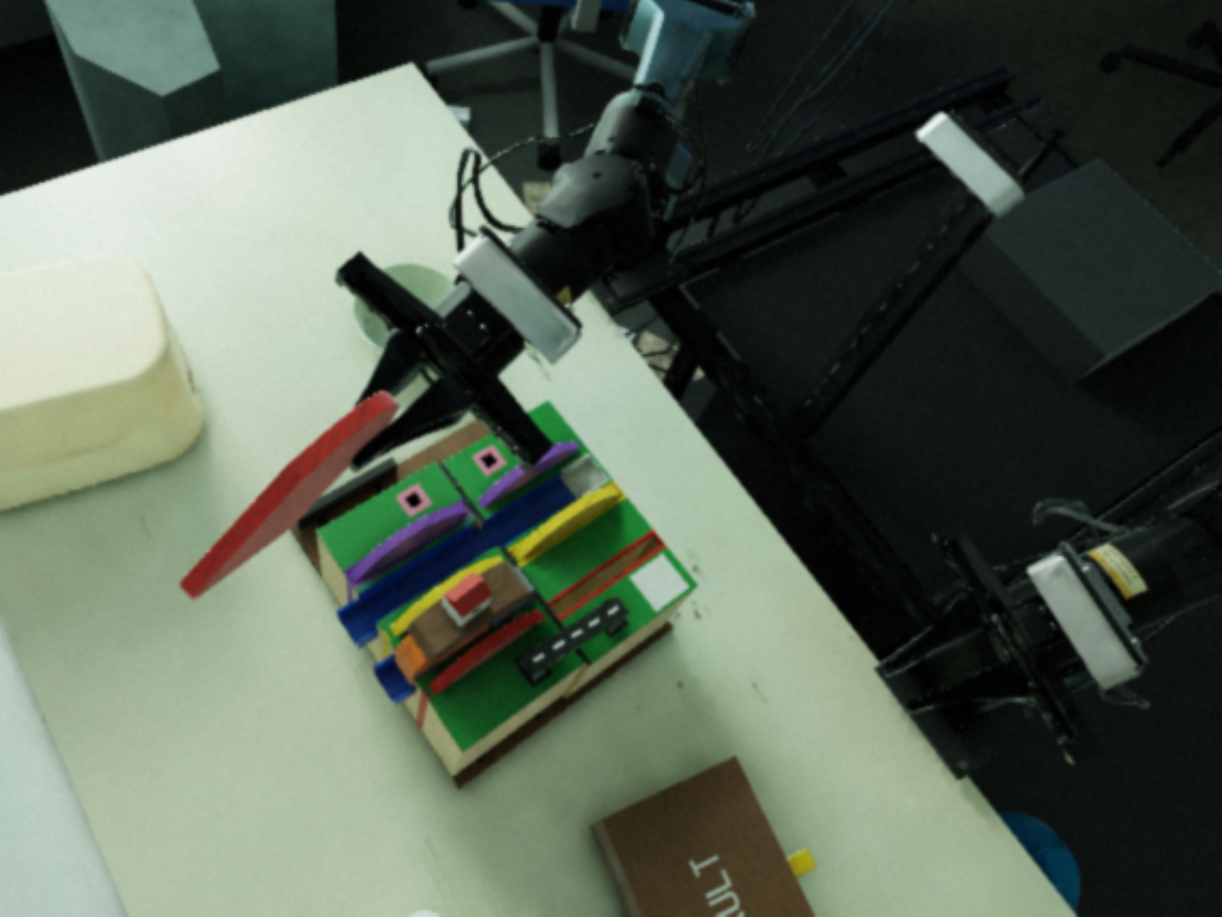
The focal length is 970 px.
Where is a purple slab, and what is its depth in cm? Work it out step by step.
Pixel: (426, 525)
Opposite edges: (350, 574), (462, 504)
Size in pixels = √((462 - 350)² + (574 - 504)²) = 132 px
Actual size ≈ 11.4 cm
Distance = focal length · actual size / size in pixels = 970 · 11.4 / 132 = 83.8 cm
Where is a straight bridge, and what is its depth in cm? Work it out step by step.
Pixel: (611, 608)
Opposite edges: (524, 669), (624, 605)
Size in pixels = √((624 - 524)² + (669 - 605)²) = 119 px
Actual size ≈ 10.1 cm
Distance = focal length · actual size / size in pixels = 970 · 10.1 / 119 = 82.3 cm
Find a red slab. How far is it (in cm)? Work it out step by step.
Pixel: (348, 430)
Opposite edges: (189, 596), (390, 395)
Size in pixels = √((390 - 189)² + (596 - 395)²) = 284 px
Actual size ≈ 13.9 cm
Distance = focal length · actual size / size in pixels = 970 · 13.9 / 284 = 47.5 cm
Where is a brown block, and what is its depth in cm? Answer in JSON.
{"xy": [447, 632], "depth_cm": 76.3}
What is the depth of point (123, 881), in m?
0.801
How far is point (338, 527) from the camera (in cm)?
84.2
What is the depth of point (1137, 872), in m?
1.667
